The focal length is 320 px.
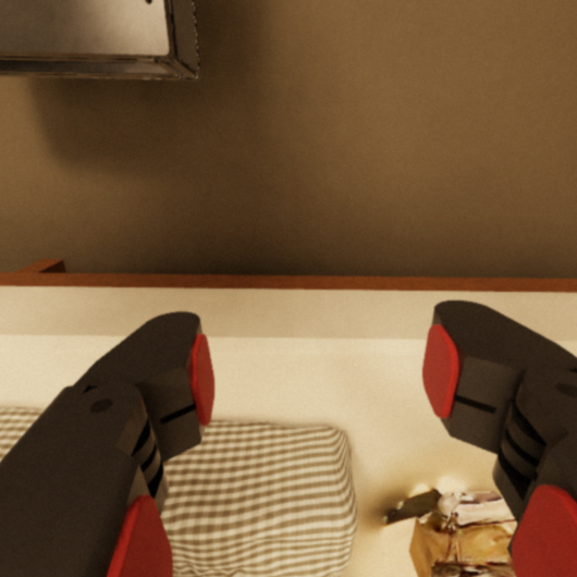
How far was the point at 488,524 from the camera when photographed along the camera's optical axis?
0.70 m

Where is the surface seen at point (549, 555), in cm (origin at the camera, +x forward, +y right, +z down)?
(6.6, 5.6, 5.9)

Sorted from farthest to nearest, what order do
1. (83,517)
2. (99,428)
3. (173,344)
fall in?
(173,344)
(99,428)
(83,517)

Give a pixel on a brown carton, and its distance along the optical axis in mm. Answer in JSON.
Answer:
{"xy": [492, 549], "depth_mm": 667}

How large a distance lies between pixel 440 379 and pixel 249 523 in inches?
18.06

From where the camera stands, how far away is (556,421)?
3.10 inches

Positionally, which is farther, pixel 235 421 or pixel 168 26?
pixel 235 421

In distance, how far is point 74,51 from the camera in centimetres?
47.6

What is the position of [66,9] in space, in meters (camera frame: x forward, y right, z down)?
(0.459, -0.301, -0.373)

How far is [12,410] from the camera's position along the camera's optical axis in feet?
1.88

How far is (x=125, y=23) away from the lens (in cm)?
46.5

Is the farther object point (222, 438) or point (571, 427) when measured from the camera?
point (222, 438)

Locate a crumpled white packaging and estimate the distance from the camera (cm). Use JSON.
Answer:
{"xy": [486, 506], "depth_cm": 69.2}

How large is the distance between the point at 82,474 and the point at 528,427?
0.12 meters

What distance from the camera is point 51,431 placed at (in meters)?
0.08

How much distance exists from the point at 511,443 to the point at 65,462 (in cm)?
12.6

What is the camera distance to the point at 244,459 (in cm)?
52.4

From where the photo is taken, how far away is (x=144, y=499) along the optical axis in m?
0.07

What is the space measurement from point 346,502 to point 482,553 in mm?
444
